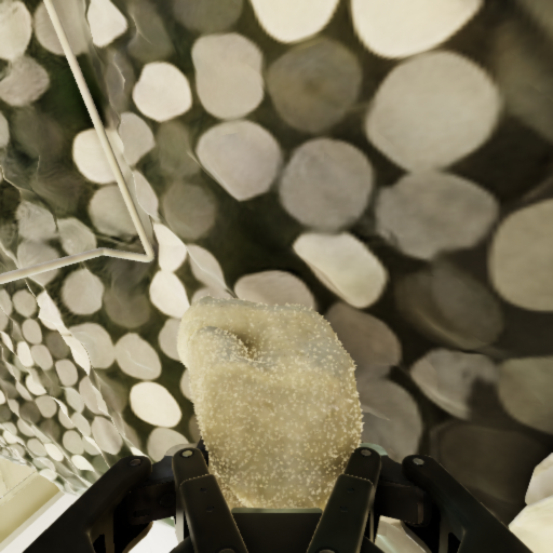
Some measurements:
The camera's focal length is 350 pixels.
Find the distance between the white wire rack @ (132, 256) and the camera.
=> approximately 0.28 metres
depth from camera for the spot at pixel (284, 158)
=> approximately 0.21 metres
Not the pixel distance, the real one: how far is the spot at pixel (76, 369) from the spot at pixel (416, 335)?
=> approximately 0.32 metres
how far away is the spot at pixel (76, 369) from the camera in this shot
=> approximately 0.35 metres
Depth of the spot at pixel (428, 111) from the viewer?
=> approximately 0.17 metres
Work out which of the spot at pixel (48, 124) and the spot at pixel (14, 318) is closer to the camera.
=> the spot at pixel (48, 124)
